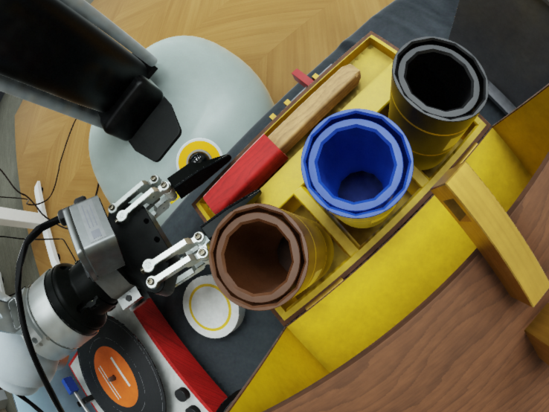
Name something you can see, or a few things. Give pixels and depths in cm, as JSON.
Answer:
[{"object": "black cylinder", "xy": [457, 92], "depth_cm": 15.7}, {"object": "blue container", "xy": [405, 179], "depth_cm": 13.8}, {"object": "brown container", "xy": [312, 236], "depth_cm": 17.5}, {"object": "black container", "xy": [431, 147], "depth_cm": 17.6}, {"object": "stick", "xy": [323, 102], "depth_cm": 22.4}]

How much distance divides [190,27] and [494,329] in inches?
48.52

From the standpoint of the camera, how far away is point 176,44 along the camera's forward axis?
1.992 ft

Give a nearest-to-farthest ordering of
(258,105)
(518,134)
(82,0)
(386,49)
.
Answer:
(518,134) < (386,49) < (82,0) < (258,105)

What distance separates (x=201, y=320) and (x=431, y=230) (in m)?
0.25

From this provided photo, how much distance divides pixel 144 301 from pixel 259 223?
12.5 cm

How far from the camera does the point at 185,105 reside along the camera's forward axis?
55.0cm

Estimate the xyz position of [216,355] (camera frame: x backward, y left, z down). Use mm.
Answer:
(-294, 69, 179)

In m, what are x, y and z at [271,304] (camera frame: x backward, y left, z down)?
(-0.154, 0.001, 0.057)

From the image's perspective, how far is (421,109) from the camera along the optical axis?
0.14m

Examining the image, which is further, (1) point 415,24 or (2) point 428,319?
(1) point 415,24

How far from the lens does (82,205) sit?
0.15m

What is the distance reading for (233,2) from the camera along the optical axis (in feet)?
2.90

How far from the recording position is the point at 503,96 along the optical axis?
20.9 cm

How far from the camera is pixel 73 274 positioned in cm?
18.4

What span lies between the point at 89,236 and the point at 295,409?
14.7 cm

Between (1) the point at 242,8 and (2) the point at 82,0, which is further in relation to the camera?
(1) the point at 242,8

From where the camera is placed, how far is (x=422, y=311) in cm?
6.5
